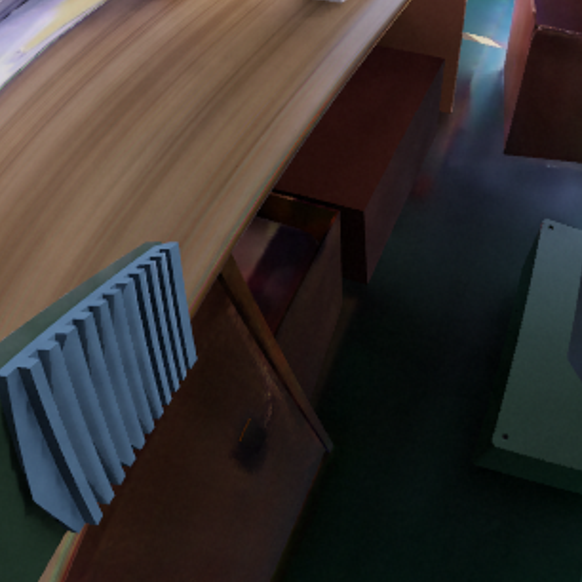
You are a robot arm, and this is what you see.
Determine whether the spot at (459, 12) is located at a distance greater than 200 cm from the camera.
no
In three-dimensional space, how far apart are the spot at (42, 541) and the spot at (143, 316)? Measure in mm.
37 mm
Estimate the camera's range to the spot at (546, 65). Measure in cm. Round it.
98 cm
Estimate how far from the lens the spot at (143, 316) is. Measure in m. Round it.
0.07 m
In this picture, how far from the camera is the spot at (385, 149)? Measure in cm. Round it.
102 cm
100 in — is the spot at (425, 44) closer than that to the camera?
yes
